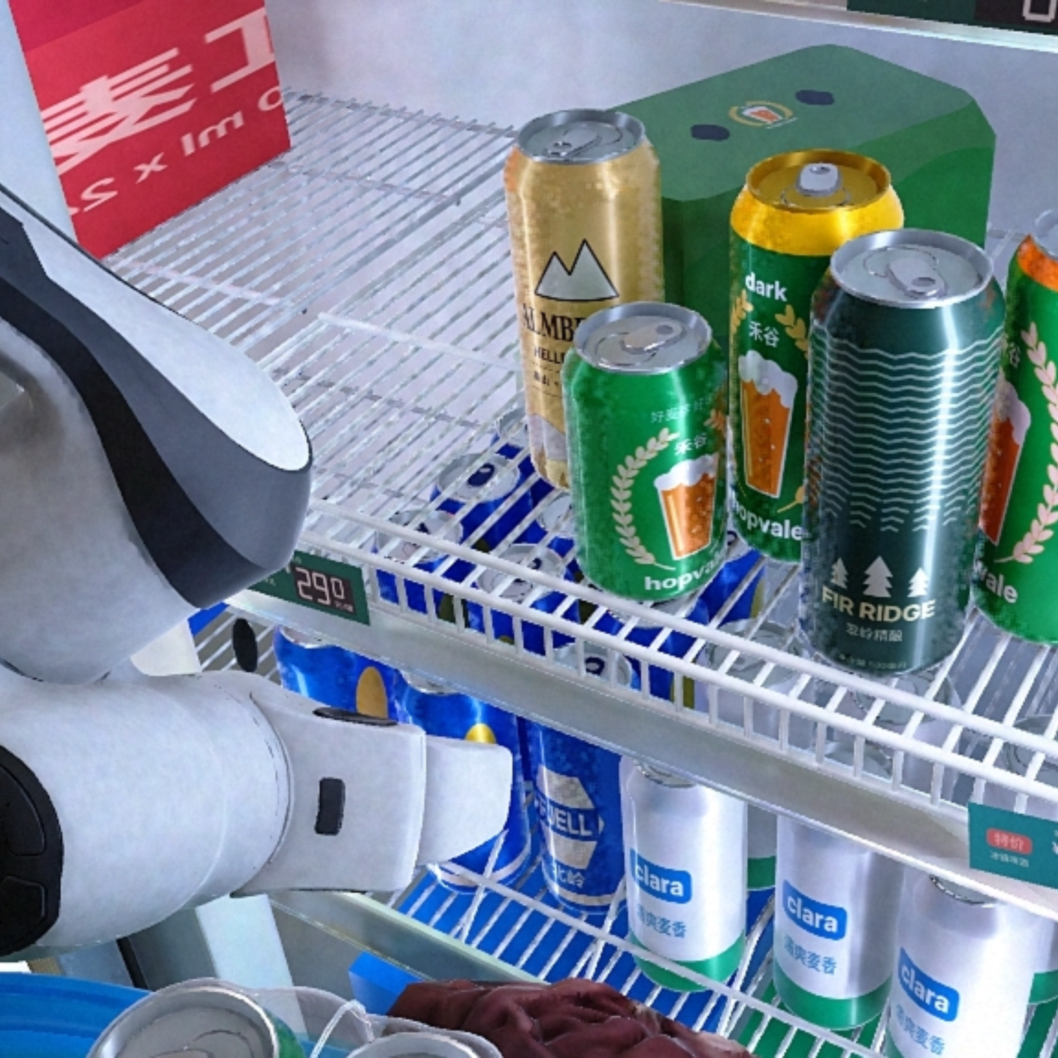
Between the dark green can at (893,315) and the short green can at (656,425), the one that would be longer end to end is the dark green can.
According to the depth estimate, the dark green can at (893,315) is 48.2 cm from the camera.
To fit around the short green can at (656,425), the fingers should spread 6.4 cm.
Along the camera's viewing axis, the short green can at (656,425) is 56.3 cm out.
